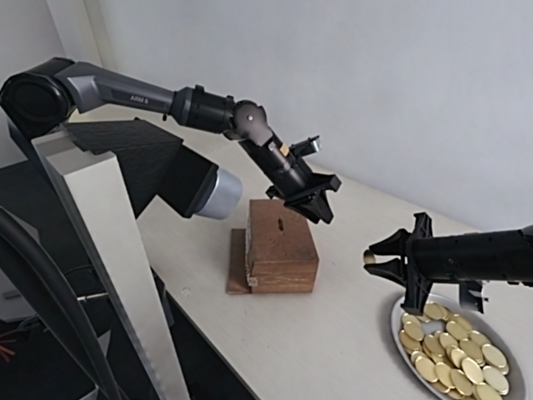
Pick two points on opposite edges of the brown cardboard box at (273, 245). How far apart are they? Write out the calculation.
Physical size ≈ 22.0 cm
Endpoints: (273, 198), (273, 293)
Apparent size = 293 − 198 = 95 px
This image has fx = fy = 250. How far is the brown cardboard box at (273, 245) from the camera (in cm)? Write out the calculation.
Distance = focal length × physical size / apparent size = 250 × 22.0 / 95 = 57.9 cm
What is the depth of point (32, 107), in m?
0.286
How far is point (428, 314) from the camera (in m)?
0.508
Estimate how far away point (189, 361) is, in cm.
107.8
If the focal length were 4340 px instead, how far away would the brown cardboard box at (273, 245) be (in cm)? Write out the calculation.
Distance = focal length × physical size / apparent size = 4340 × 22.0 / 95 = 1005.1 cm
